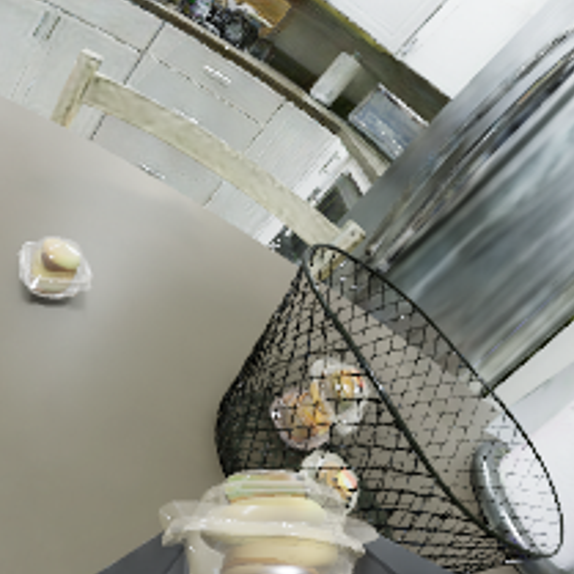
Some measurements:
closer one (the wooden chair @ (83, 70), the black mesh basket @ (374, 514)) = the black mesh basket
range offset pixel (567, 435) behind pixel (160, 429) = 16.4 centimeters
pixel (42, 317) camera depth = 26.4 centimeters
camera-to-pixel (100, 366) distance = 26.5 centimeters
camera range to pixel (427, 152) = 129.4 centimeters
depth at pixel (443, 133) = 128.0 centimeters
